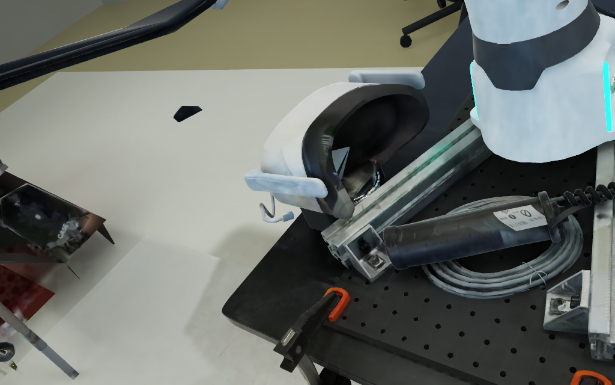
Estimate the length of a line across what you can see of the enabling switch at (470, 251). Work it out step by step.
True size ≈ 19.2 cm
Edges: (392, 265), (582, 233)
Apparent size = √((582 − 392)² + (265 − 233)²) = 193 px
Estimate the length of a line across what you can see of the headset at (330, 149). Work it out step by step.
True size ≈ 25.0 cm
Edges: (271, 223), (396, 70)
Apparent size = √((396 − 271)² + (223 − 70)²) = 198 px
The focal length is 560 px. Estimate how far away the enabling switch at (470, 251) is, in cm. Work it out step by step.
Depth = focal length × true size / apparent size = 560 × 19.2 / 193 = 55.7 cm
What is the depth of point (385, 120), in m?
0.70
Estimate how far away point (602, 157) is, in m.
0.58
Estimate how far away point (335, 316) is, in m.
0.60
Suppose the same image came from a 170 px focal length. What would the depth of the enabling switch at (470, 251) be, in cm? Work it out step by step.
Depth = focal length × true size / apparent size = 170 × 19.2 / 193 = 16.9 cm
